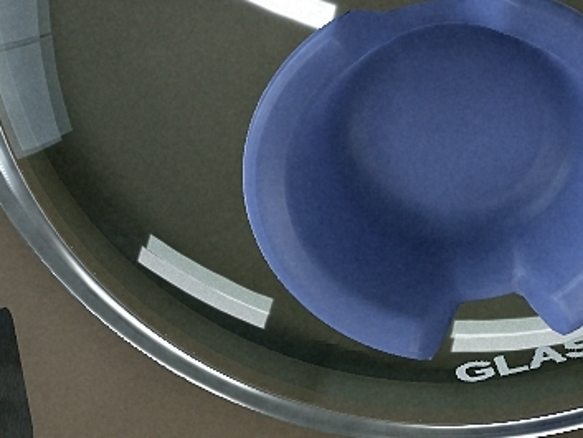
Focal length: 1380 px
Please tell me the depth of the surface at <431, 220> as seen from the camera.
About 8.5 inches

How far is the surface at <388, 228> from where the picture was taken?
About 8.4 inches

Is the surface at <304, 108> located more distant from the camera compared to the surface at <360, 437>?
Nope

